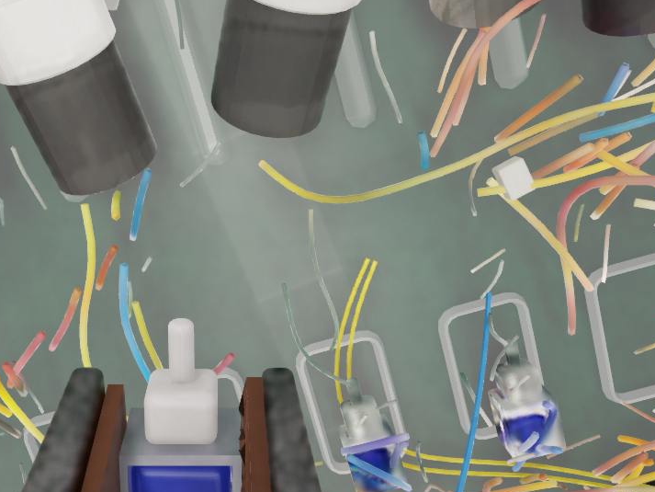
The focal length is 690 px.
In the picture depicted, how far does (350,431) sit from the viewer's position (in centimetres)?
17.4

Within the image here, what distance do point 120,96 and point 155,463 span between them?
0.083 meters

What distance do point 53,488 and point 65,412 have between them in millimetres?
12

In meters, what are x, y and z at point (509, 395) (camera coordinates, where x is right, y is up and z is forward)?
(0.044, -0.037, 0.178)

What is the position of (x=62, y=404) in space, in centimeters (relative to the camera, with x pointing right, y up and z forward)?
(-3.1, -1.9, 7.7)

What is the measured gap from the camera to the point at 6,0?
11.5 cm

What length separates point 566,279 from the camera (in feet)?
0.552

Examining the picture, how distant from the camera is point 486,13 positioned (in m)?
0.146

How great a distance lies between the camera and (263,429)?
78 mm

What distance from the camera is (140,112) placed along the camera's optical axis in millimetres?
144

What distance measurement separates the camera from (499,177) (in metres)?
0.146

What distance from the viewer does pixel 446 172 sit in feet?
0.500

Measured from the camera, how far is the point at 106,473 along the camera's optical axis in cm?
7.1

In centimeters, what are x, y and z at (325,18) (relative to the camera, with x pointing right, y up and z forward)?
(-0.1, 4.1, 12.5)
